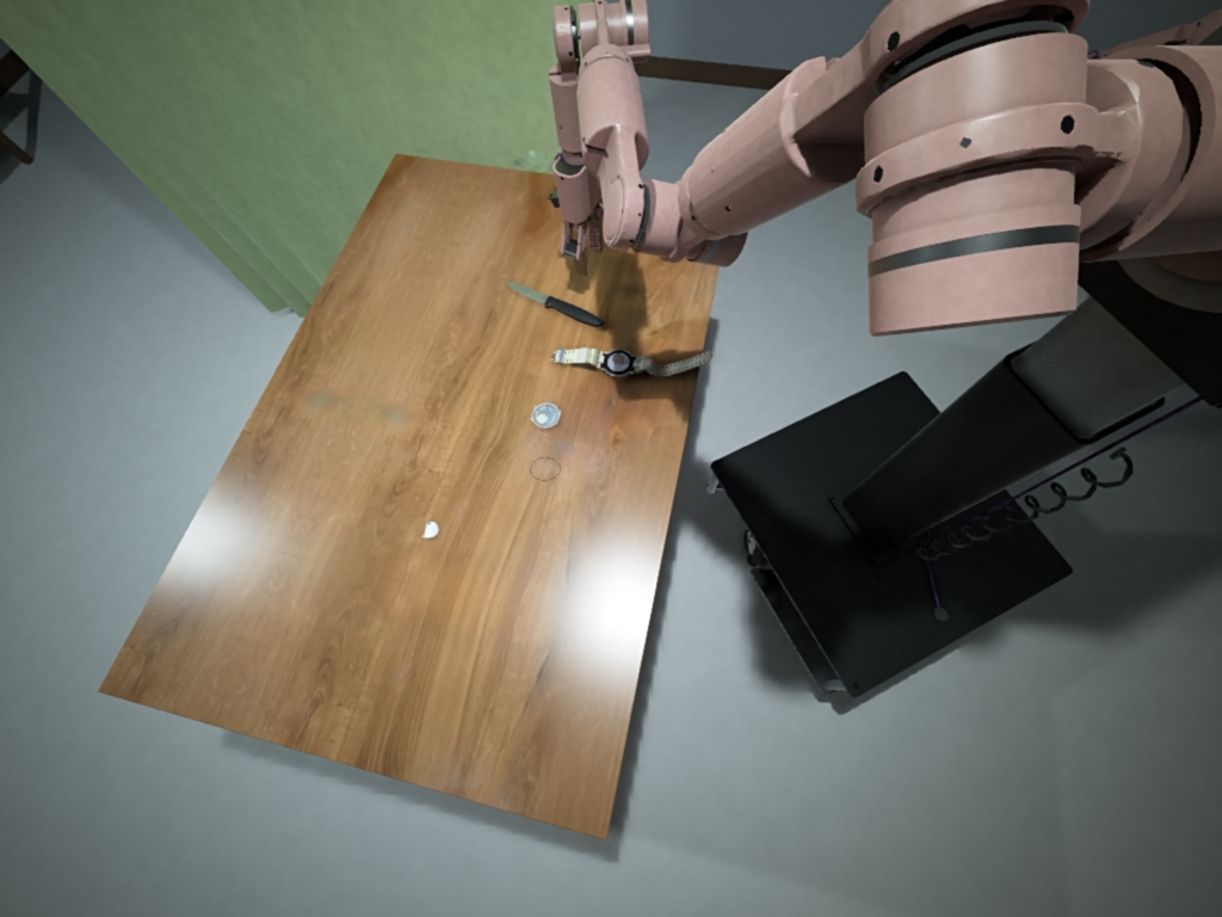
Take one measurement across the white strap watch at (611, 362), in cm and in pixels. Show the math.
Real span ≈ 24.0 cm
Opposite edges: (553, 362), (701, 364)
Apparent span = sqrt((701 - 553)^2 + (364 - 362)^2) = 148 px
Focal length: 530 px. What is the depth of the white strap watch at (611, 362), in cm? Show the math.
Distance = focal length * real span / apparent span = 530 * 24.0 / 148 = 85.9 cm
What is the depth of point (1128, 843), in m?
1.19
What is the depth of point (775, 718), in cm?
131.7
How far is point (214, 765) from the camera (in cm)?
132.4
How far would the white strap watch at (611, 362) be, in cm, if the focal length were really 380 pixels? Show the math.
Distance = focal length * real span / apparent span = 380 * 24.0 / 148 = 61.6 cm
